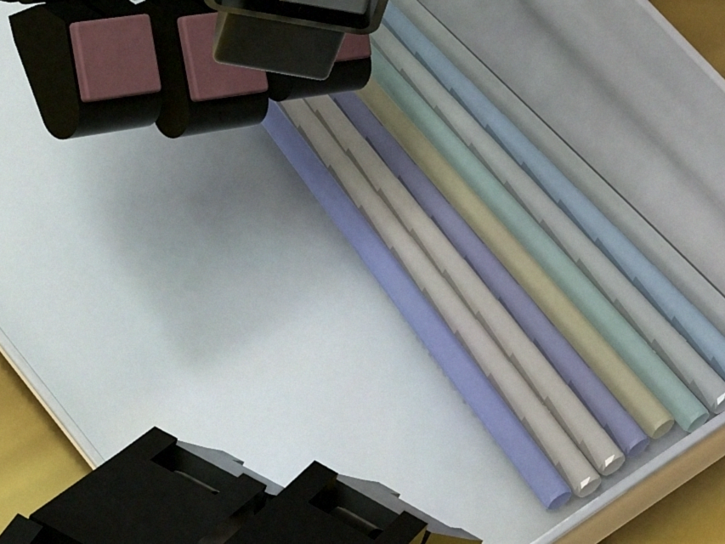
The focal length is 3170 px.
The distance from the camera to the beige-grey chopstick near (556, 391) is 82.3 cm.
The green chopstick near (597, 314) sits 83.6 cm from the camera.
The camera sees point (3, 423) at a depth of 83.5 cm.
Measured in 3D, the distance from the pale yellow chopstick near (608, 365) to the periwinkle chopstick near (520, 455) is 3.5 cm.
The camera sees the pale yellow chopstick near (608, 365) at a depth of 82.7 cm.
